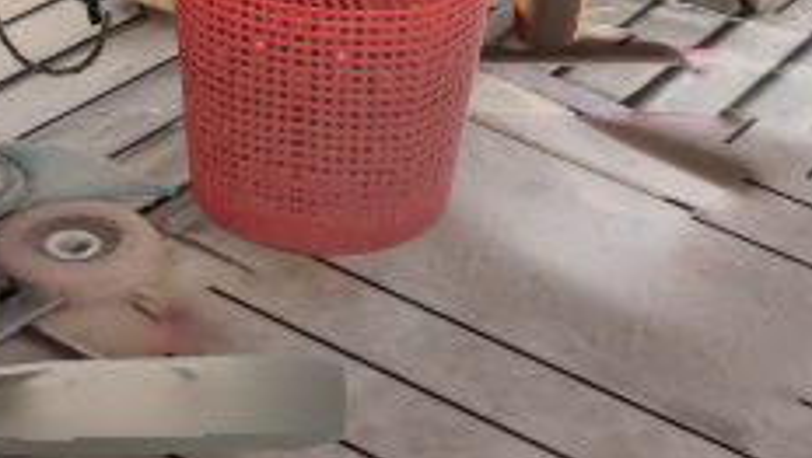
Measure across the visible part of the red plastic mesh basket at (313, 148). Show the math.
Actual span ≈ 21.3 cm
Edge pixels: (178, 48), (478, 48)
Span in pixels = 478 - 178 = 300 px
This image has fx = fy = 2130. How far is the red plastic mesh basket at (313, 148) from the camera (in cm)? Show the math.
Depth = focal length × actual span / span in pixels = 2130 × 21.3 / 300 = 151.2 cm
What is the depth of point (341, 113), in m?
1.487
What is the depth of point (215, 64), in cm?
149.1
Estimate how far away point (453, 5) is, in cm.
148.3
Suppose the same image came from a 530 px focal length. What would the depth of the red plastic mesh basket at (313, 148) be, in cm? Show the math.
Depth = focal length × actual span / span in pixels = 530 × 21.3 / 300 = 37.6 cm
